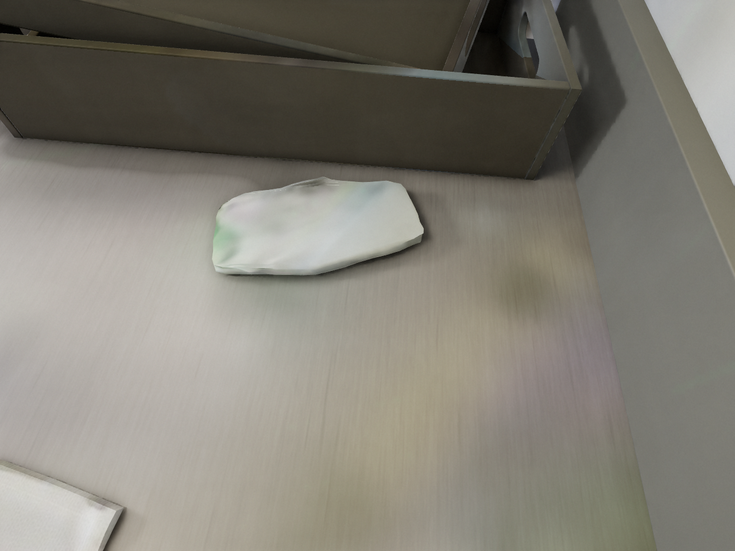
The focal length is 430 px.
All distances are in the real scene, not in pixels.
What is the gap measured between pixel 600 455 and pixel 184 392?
244mm

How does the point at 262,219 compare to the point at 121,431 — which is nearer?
the point at 121,431

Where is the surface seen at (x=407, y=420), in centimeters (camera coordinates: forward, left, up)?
(25.0, -2.4, -8.5)

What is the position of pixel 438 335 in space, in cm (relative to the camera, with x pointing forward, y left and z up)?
(27.9, -4.6, -3.9)

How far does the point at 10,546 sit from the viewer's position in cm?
20.6

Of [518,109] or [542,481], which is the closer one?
[542,481]

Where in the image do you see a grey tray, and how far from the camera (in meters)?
(214, 106), 0.313 meters

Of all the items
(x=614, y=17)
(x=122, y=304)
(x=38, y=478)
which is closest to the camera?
(x=38, y=478)

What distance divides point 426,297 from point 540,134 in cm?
15.0

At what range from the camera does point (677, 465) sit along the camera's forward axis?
0.214m

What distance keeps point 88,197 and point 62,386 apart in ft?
0.484

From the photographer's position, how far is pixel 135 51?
0.281m

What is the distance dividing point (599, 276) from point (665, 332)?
7.9cm

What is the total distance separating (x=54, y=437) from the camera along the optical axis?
0.770ft

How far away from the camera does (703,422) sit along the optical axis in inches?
7.91

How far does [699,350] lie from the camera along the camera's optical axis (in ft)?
0.684

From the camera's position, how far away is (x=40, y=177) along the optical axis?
331 mm

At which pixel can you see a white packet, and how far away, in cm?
(302, 240), 29.9 cm

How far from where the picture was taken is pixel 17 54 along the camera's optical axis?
0.943 ft
